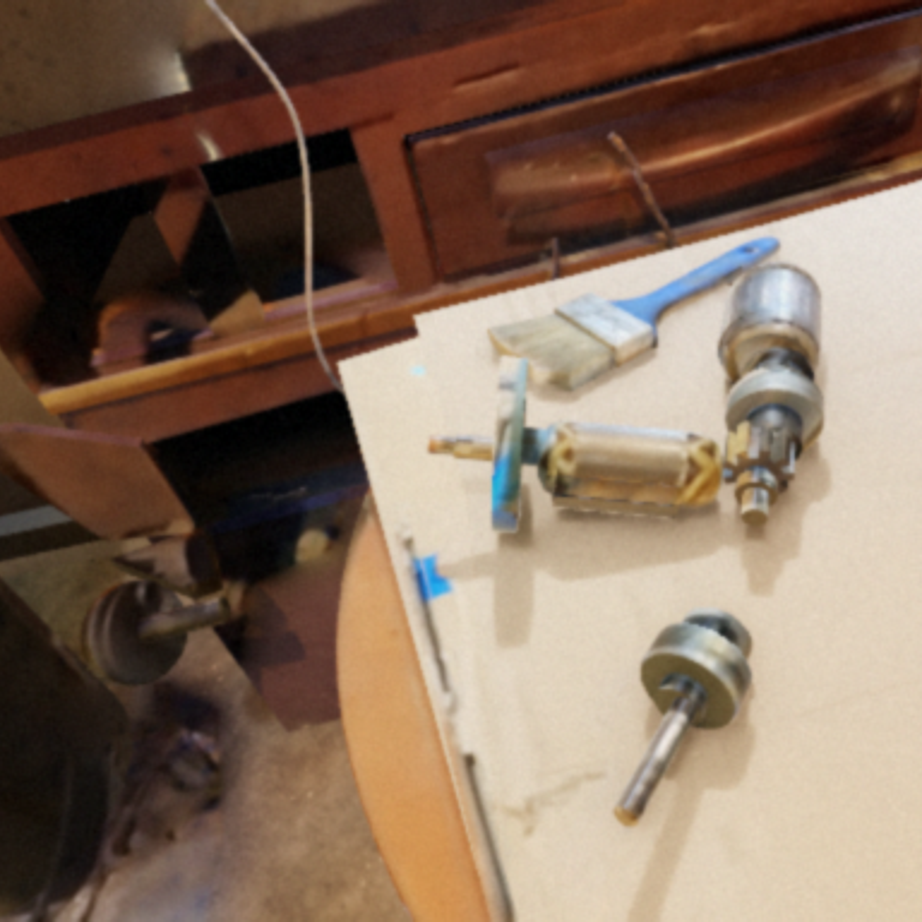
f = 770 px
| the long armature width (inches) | 1.7 |
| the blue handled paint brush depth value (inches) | 18.6 |
